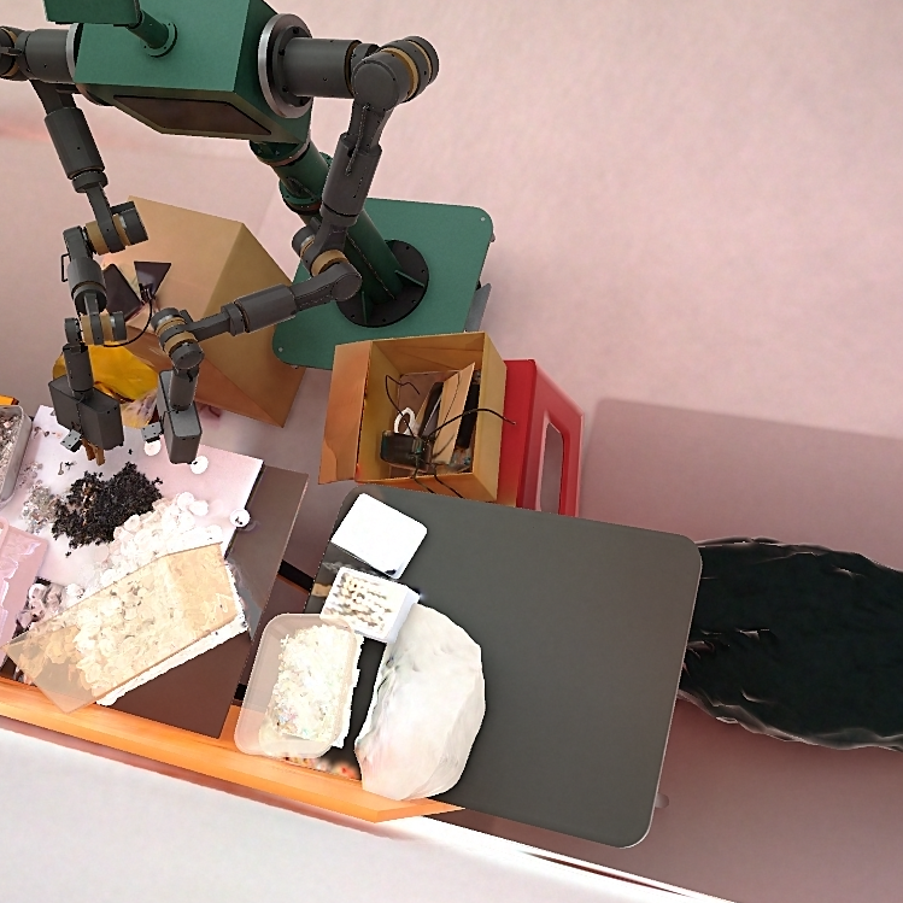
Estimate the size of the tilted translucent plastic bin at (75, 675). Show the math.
Physical size ≈ 34.6 cm
Opposite edges: (33, 682), (227, 573)
Apparent size = √((227 − 33)² + (682 − 573)²) = 223 px
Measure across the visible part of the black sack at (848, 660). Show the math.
Physical size ≈ 39.0 cm
Opposite edges: (834, 748), (865, 555)
Apparent size = √((865 − 834)² + (748 − 555)²) = 195 px
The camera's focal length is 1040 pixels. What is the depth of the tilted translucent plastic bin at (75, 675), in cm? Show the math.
Distance = focal length × physical size / apparent size = 1040 × 34.6 / 223 = 161.4 cm
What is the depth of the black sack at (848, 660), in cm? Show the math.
Distance = focal length × physical size / apparent size = 1040 × 39.0 / 195 = 208.0 cm
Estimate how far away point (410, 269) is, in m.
2.623
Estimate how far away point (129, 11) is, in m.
1.548
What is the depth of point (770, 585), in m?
2.094
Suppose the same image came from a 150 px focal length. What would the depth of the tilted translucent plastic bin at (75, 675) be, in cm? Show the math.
Distance = focal length × physical size / apparent size = 150 × 34.6 / 223 = 23.3 cm
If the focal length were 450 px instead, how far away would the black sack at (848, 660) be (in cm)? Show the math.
Distance = focal length × physical size / apparent size = 450 × 39.0 / 195 = 90.0 cm
